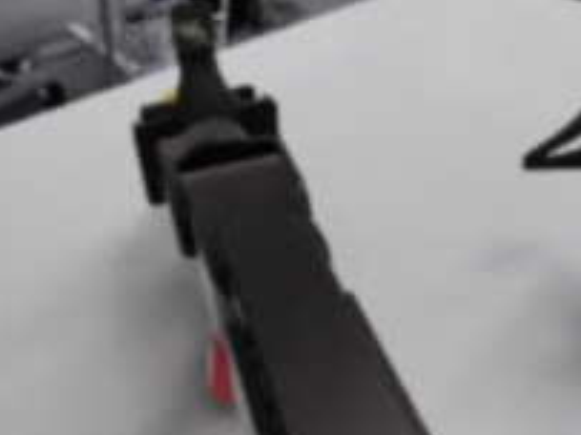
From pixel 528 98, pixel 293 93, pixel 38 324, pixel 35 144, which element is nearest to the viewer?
pixel 38 324

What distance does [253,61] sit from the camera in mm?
809

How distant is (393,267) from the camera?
549 millimetres

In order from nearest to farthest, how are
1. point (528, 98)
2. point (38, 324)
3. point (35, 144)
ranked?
point (38, 324), point (35, 144), point (528, 98)

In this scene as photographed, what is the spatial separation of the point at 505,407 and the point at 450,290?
113mm

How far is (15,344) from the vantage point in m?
0.42

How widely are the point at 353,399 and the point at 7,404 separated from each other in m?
0.32

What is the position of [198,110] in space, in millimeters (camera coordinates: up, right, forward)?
(72, -65, 339)

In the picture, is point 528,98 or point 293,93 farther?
point 528,98

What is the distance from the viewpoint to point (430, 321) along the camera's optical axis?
1.671 feet

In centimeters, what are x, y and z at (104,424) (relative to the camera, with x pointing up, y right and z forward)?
(-15.9, -14.7, 38.9)

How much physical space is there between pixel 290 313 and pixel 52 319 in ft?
1.05

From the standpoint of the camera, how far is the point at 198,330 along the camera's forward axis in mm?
460

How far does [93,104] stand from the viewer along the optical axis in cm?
67.6

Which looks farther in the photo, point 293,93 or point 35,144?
point 293,93

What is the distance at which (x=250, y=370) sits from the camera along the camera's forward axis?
203 mm

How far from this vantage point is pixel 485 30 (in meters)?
0.97

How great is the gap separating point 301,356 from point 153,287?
0.32 meters

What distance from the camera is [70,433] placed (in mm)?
380

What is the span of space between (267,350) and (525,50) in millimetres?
890

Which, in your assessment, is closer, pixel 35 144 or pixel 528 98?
pixel 35 144

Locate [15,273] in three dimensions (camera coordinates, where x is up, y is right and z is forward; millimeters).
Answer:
(-55, -271, 467)

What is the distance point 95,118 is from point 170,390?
0.40m
